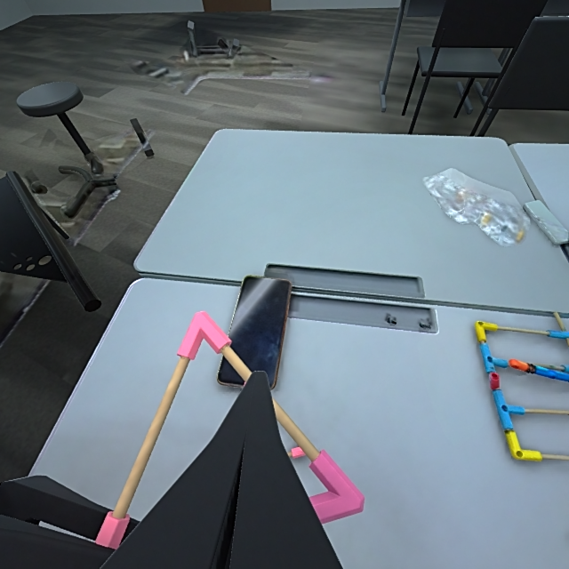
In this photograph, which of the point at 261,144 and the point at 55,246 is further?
the point at 55,246

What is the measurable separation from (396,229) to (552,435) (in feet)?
1.103

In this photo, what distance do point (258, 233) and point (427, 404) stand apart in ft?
1.190

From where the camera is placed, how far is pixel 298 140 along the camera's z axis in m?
0.666

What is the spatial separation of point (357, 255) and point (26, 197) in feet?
4.174

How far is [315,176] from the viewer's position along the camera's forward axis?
22.98 inches

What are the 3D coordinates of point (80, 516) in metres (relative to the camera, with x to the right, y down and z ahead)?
(-0.092, 0.104, 0.124)

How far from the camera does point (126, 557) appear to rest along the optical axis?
0.124 ft

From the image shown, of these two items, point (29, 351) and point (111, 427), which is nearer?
point (111, 427)

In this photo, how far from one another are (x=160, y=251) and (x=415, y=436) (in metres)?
0.467

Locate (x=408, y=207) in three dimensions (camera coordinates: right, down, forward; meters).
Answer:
(0.233, -0.145, 0.518)

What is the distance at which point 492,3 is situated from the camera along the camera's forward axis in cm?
117.1

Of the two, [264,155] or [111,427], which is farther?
[264,155]

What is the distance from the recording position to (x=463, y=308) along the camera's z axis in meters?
0.397

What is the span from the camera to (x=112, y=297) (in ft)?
3.884

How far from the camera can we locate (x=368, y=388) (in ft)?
1.121

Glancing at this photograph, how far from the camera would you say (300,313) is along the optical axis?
1.351 feet
